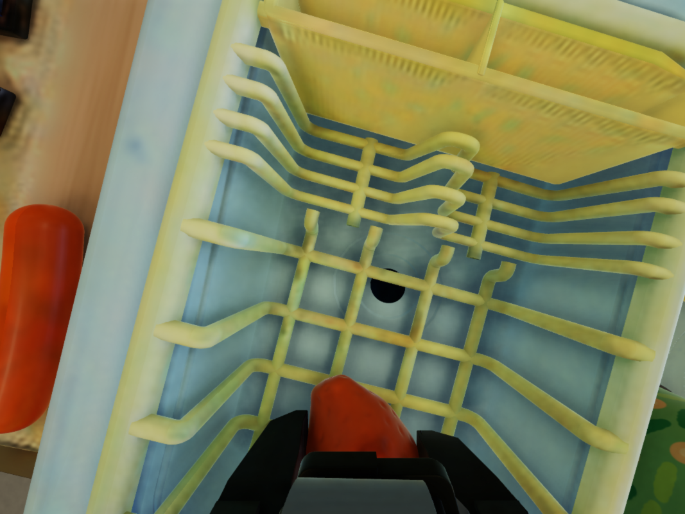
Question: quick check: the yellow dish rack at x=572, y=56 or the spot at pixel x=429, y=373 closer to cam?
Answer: Pretty sure it's the yellow dish rack at x=572, y=56.

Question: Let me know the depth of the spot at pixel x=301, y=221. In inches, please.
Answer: Estimated at 5.2 in.

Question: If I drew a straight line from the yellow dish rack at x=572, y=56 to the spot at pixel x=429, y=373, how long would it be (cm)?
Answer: My estimate is 12.1 cm.

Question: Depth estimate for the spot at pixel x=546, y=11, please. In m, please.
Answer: I'd estimate 0.071 m.

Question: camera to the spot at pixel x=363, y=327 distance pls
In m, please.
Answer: About 0.124 m from the camera.

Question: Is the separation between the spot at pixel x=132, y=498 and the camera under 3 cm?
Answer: nope

